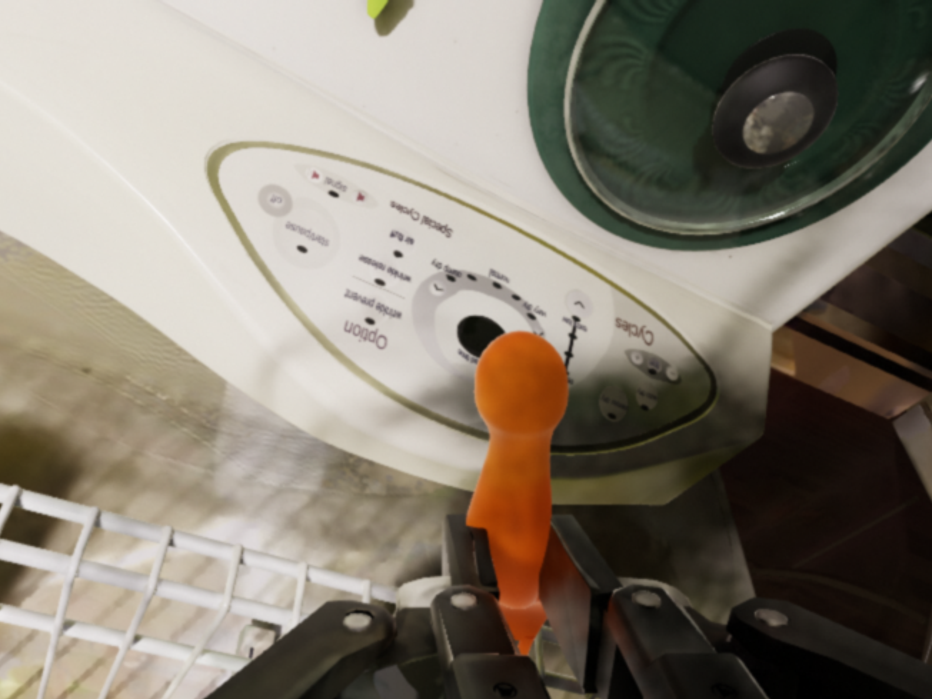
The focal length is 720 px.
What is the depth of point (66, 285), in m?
0.70
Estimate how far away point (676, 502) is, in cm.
89.7
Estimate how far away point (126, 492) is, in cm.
60.5
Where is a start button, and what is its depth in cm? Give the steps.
Pixel: (305, 227)
Edges: (287, 215), (325, 254)
Size in the image = √((325 − 287)² + (254 − 215)²) = 54 px
Actual size ≈ 2.9 cm
Depth = focal length × actual size / size in the image = 720 × 2.9 / 54 = 38.7 cm
